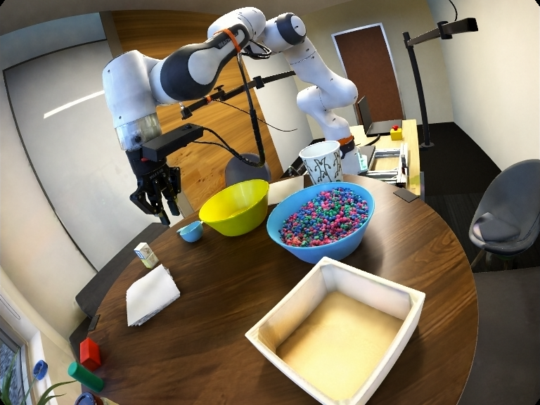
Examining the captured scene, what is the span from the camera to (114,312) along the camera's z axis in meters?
0.393

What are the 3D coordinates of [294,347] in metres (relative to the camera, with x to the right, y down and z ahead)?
(0.029, 0.169, 0.230)

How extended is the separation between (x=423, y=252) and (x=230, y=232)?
0.368m

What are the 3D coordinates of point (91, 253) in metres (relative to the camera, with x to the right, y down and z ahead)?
(-1.297, 0.370, 1.286)

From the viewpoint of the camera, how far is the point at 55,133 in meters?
1.055

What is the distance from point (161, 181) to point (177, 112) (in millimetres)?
1938

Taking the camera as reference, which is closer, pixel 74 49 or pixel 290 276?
pixel 290 276

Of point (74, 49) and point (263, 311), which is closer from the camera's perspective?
point (263, 311)

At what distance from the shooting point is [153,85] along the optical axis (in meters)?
0.341

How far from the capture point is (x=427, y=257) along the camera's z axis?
0.874ft

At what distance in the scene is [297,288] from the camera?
24.2 cm

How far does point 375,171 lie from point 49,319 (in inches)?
85.98

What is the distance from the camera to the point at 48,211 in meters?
1.033

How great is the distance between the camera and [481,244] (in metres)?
0.778

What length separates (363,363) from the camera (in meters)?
0.183

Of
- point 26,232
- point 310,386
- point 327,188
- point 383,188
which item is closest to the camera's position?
point 310,386

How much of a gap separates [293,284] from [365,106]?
4.934ft

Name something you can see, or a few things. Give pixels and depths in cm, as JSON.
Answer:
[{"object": "paper cup", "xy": [316, 162], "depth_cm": 43.3}, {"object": "chair", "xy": [504, 206], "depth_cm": 74.7}, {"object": "wooden box", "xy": [339, 355], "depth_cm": 20.2}, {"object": "yellow bowl", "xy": [242, 216], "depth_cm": 44.7}, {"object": "blue bowl", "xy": [335, 254], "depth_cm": 30.5}, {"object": "white napkins", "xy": [139, 297], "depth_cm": 39.1}]
